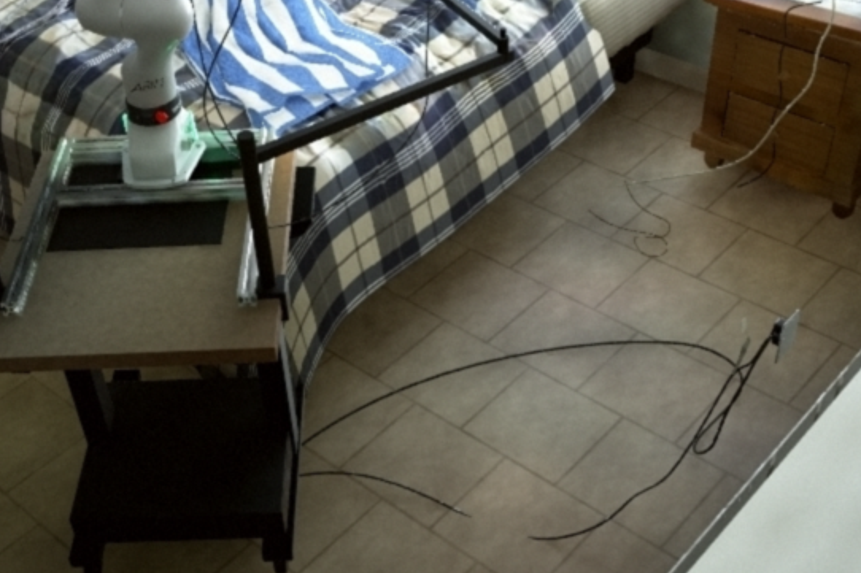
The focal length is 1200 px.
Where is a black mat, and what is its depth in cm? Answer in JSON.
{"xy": [86, 234], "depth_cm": 253.6}
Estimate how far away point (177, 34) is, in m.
2.42
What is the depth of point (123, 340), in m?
2.28
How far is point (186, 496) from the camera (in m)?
2.71
